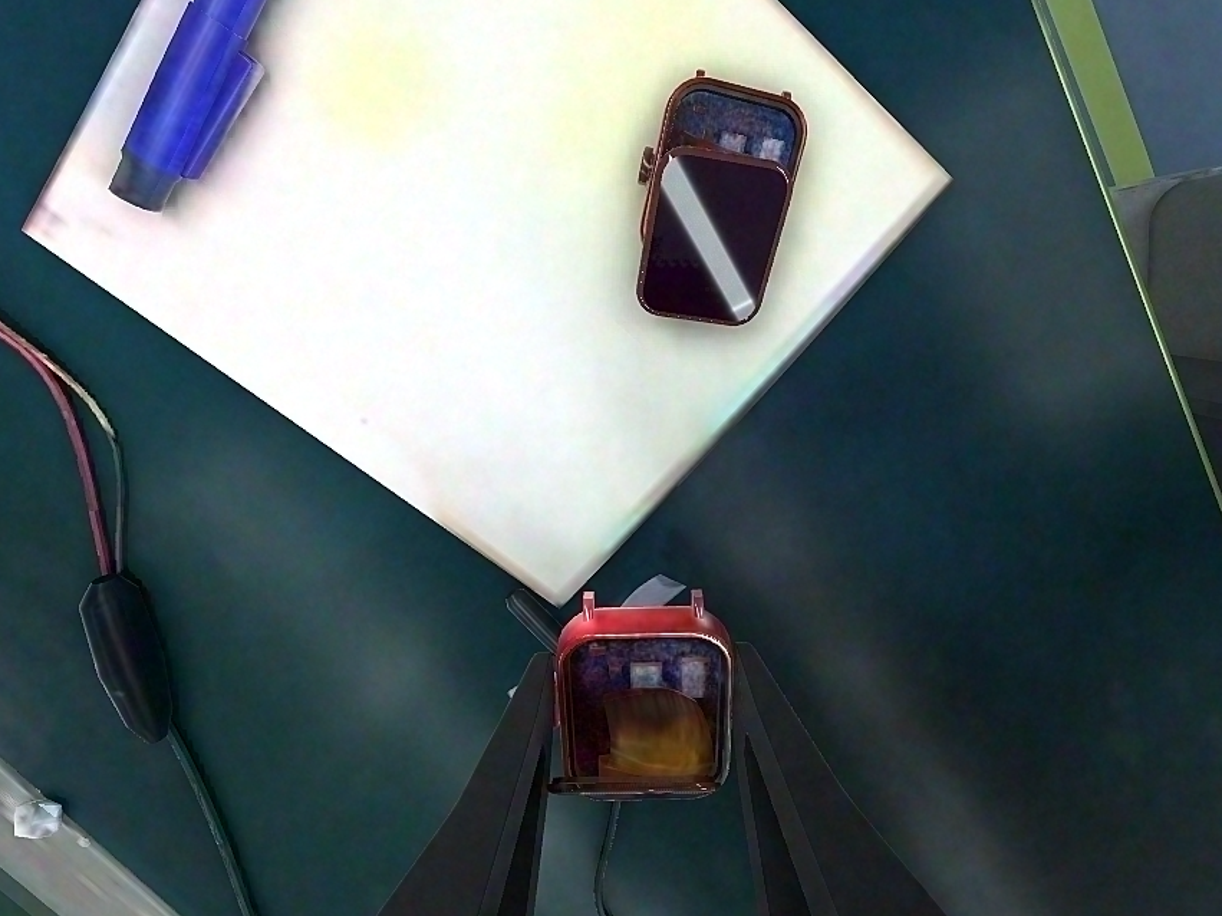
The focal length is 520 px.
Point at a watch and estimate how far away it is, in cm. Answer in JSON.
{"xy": [646, 691], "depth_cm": 10.4}
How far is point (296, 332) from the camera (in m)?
0.149
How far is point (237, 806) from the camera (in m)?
0.194
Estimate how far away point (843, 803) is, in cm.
6.8
